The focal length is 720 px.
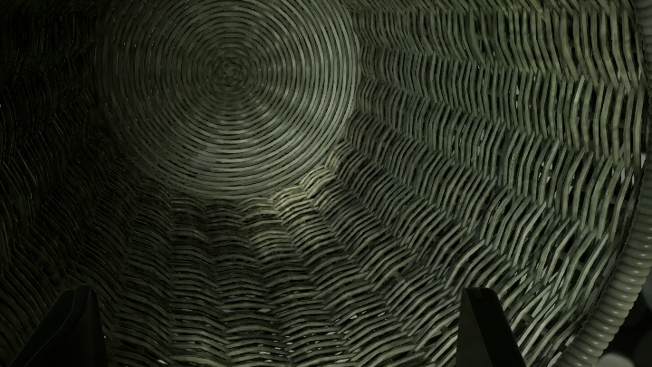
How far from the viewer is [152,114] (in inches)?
18.74

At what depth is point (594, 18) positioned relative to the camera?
11.27 inches

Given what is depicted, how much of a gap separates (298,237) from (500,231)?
5.80 inches

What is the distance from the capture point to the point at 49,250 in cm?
31.1

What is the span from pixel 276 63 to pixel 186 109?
69 millimetres

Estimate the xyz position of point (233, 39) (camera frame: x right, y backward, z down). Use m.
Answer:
(-0.062, -0.479, -0.096)

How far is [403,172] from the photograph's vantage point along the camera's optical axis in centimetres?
44.2

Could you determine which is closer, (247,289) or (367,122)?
(247,289)

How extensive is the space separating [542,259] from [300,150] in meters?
0.23

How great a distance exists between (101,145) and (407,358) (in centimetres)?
23.5

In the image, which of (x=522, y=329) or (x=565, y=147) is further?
(x=522, y=329)

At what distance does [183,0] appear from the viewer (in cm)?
46.0

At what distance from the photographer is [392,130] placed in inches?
18.36

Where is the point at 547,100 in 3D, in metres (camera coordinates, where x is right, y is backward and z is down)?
(0.105, -0.338, -0.039)

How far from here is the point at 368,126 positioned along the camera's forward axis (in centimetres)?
49.7

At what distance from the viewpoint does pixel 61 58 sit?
1.232ft

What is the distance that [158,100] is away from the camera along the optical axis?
474 millimetres

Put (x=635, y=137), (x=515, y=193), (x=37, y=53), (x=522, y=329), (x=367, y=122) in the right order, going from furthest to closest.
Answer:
(x=522, y=329)
(x=367, y=122)
(x=515, y=193)
(x=37, y=53)
(x=635, y=137)

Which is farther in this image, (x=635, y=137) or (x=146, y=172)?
(x=146, y=172)

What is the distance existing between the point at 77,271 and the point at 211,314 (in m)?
0.08

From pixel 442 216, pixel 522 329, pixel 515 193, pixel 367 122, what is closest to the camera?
pixel 515 193

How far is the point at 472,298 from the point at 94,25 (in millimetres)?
375

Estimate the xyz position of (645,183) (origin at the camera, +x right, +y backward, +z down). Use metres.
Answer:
(0.125, -0.281, 0.000)
